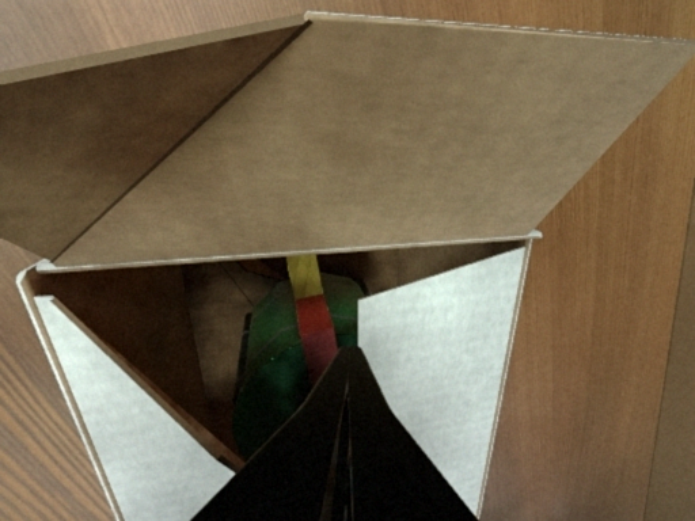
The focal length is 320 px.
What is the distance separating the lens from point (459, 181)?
7.1 centimetres

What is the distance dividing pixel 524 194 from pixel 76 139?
0.287 feet

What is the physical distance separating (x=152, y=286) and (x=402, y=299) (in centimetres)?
11.7

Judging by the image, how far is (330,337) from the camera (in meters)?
0.134

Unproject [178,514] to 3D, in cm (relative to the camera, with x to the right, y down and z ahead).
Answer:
(-5.9, 8.9, 11.3)

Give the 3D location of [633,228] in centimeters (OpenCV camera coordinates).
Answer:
(24.4, -2.7, 27.6)

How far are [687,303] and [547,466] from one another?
22.7 centimetres

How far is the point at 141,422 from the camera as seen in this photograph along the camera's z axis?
96 mm

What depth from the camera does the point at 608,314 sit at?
307mm

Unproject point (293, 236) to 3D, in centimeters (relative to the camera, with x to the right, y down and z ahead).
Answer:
(-1.4, -0.6, 8.3)

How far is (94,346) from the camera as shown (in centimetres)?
8.5

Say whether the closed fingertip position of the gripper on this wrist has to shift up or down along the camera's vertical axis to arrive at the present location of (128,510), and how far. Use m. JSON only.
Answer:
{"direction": "down", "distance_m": 0.052}

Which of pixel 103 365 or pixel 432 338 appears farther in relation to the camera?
pixel 432 338

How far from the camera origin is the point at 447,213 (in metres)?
0.083

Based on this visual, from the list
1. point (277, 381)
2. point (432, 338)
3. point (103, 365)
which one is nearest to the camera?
point (103, 365)

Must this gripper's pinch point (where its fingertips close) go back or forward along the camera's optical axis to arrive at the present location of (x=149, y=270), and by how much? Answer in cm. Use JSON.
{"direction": "forward", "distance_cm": 5.3}

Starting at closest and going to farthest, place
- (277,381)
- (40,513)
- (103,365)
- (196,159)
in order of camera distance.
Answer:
(196,159)
(103,365)
(277,381)
(40,513)

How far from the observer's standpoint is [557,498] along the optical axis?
404 mm

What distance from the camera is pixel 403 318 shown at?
109 mm

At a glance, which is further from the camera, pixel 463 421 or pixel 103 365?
pixel 463 421

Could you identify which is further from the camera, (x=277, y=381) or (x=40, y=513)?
(x=40, y=513)

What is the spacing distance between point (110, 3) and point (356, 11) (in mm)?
118

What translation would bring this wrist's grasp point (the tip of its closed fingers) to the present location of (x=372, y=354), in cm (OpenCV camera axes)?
(0.8, 0.2, 1.6)

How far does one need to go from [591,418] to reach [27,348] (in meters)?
0.507

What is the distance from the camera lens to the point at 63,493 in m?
0.236

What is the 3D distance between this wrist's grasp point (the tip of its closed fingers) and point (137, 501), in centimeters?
8.6

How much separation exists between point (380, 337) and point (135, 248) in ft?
0.248
